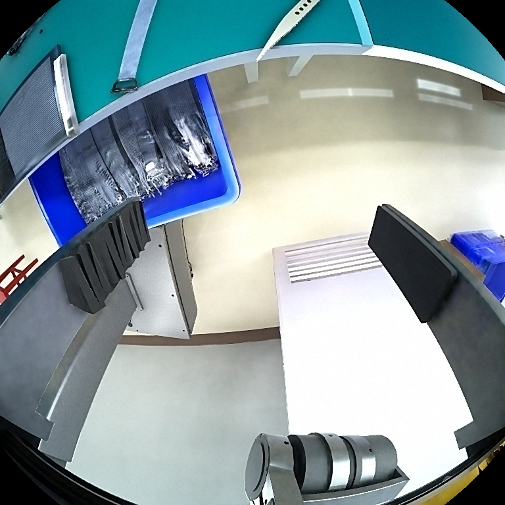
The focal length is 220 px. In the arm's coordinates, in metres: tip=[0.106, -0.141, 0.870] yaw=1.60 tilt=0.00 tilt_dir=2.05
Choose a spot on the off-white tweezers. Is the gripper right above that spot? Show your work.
Off-white tweezers: at (290, 18)
Where the gripper would land: (258, 138)
Gap right in the image ≈ 0.021 m
Gap up in the image ≈ 0.125 m
Image right, in the arm's axes = (cos(yaw), sin(yaw)) = (cos(1.60), sin(1.60)) = (-0.029, 1.000)
Image up, in the arm's axes = (-sin(yaw), cos(yaw)) = (-1.000, -0.029)
Move = gap right * image right + gap up * image up = 0.021 * (-0.029, 1.000) + 0.125 * (-1.000, -0.029) = (-0.126, 0.017) m
Goal = tip + move = (0.106, -0.141) + (-0.126, 0.017) = (-0.020, -0.124) m
Length of the move = sqrt((-0.126)^2 + 0.017^2) = 0.127 m
Lined up (within 0.02 m)? 0.127 >= 0.02, so no
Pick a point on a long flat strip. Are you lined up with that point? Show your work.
Long flat strip: at (131, 62)
Where the gripper would land: (258, 138)
Gap right in the image ≈ -0.100 m
Gap up in the image ≈ 0.102 m
Image right, in the arm's axes = (cos(yaw), sin(yaw)) = (cos(1.60), sin(1.60)) = (-0.029, 1.000)
Image up, in the arm's axes = (-sin(yaw), cos(yaw)) = (-1.000, -0.029)
Move = gap right * image right + gap up * image up = -0.100 * (-0.029, 1.000) + 0.102 * (-1.000, -0.029) = (-0.099, -0.103) m
Goal = tip + move = (0.106, -0.141) + (-0.099, -0.103) = (0.007, -0.244) m
Length of the move = sqrt((-0.099)^2 + (-0.103)^2) = 0.143 m
Lined up (within 0.02 m)? 0.143 >= 0.02, so no
